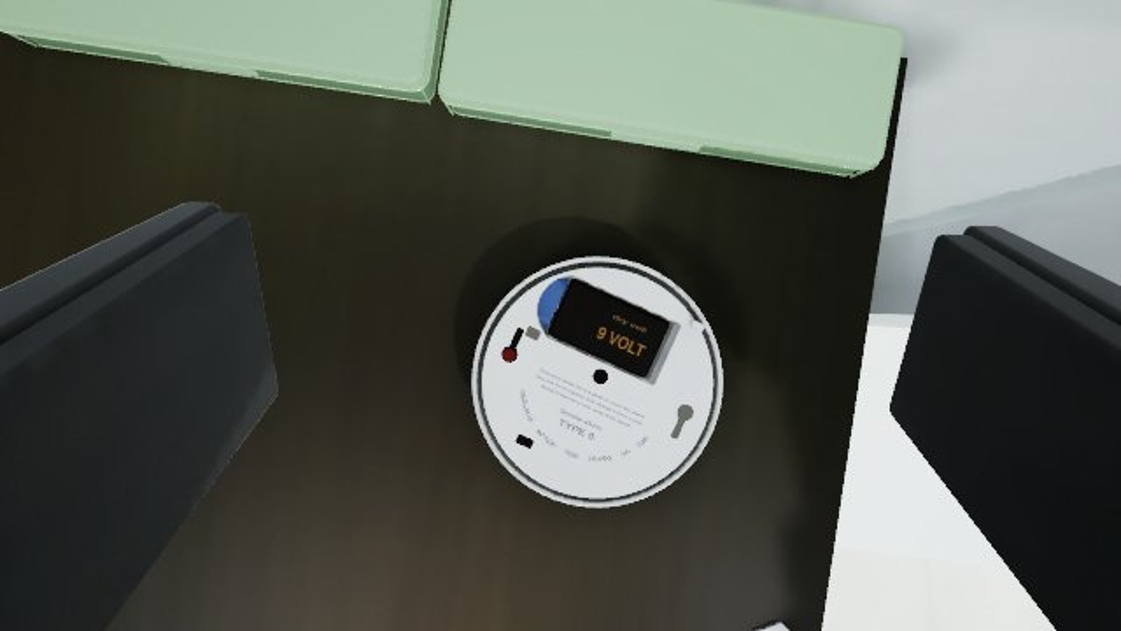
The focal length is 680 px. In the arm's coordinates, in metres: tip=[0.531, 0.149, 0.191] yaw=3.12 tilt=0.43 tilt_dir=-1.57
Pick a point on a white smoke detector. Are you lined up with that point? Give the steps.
White smoke detector: pixel (531, 419)
Spot straight below the gripper: (574, 308)
Offset right in the picture ≈ -0.016 m
Offset up in the picture ≈ -0.045 m
Picture right, in the arm's axes = (cos(yaw), sin(yaw)) = (cos(3.12), sin(3.12)) = (-1.000, 0.022)
Picture up, in the arm's axes = (-sin(yaw), cos(yaw)) = (-0.022, -1.000)
Move = offset right * picture right + offset up * picture up = -0.016 * (-1.000, 0.022) + (-0.045) * (-0.022, -1.000) = (0.017, 0.045) m
Goal = tip + move = (0.531, 0.149) + (0.017, 0.045) = (0.548, 0.194) m
Length of the move = sqrt(0.017^2 + 0.045^2) = 0.048 m
Lined up (within 0.02 m)? 0.048 >= 0.02, so no
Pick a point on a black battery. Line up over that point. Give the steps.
Black battery: pixel (606, 339)
Spot straight below the gripper: (574, 308)
Offset right in the picture ≈ 0.014 m
Offset up in the picture ≈ -0.012 m
Picture right, in the arm's axes = (cos(yaw), sin(yaw)) = (cos(3.12), sin(3.12)) = (-1.000, 0.022)
Picture up, in the arm's axes = (-sin(yaw), cos(yaw)) = (-0.022, -1.000)
Move = offset right * picture right + offset up * picture up = 0.014 * (-1.000, 0.022) + (-0.012) * (-0.022, -1.000) = (-0.014, 0.012) m
Goal = tip + move = (0.531, 0.149) + (-0.014, 0.012) = (0.517, 0.161) m
Length of the move = sqrt((-0.014)^2 + 0.012^2) = 0.018 m
Lined up before moving (within 0.02 m)? 0.018 < 0.02, so yes
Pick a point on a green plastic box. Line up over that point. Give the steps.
Green plastic box: pixel (591, 60)
Spot straight below the gripper: (574, 308)
Offset right in the picture ≈ 0.005 m
Offset up in the picture ≈ 0.101 m
Picture right, in the arm's axes = (cos(yaw), sin(yaw)) = (cos(3.12), sin(3.12)) = (-1.000, 0.022)
Picture up, in the arm's axes = (-sin(yaw), cos(yaw)) = (-0.022, -1.000)
Move = offset right * picture right + offset up * picture up = 0.005 * (-1.000, 0.022) + 0.101 * (-0.022, -1.000) = (-0.007, -0.101) m
Goal = tip + move = (0.531, 0.149) + (-0.007, -0.101) = (0.524, 0.048) m
Length of the move = sqrt((-0.007)^2 + (-0.101)^2) = 0.101 m
Lined up before moving (within 0.02 m)? 0.101 >= 0.02, so no
